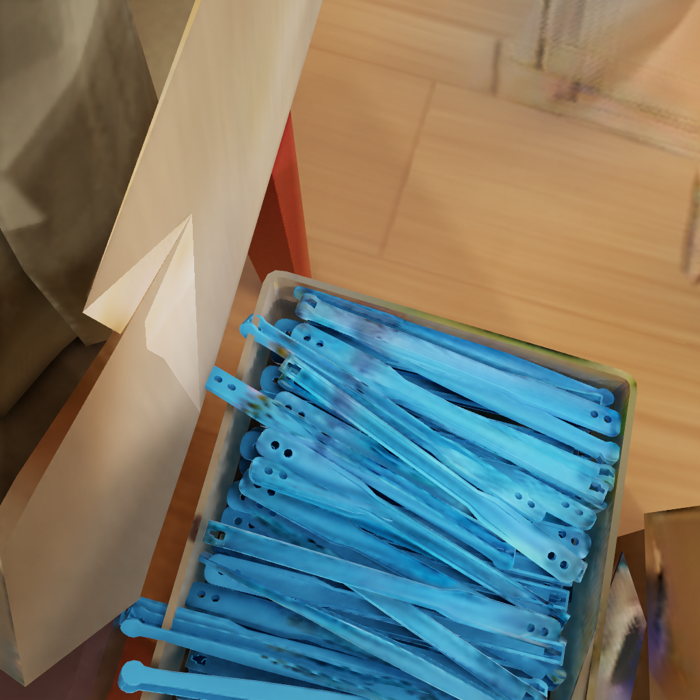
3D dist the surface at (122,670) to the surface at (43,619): 4.1 inches
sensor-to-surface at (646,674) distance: 17.0 inches
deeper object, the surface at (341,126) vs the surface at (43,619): The surface at (341,126)
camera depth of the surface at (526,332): 30.0 inches
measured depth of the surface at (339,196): 31.4 inches
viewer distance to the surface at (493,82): 33.1 inches
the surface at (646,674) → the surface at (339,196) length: 19.6 inches
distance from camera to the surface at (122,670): 11.7 inches
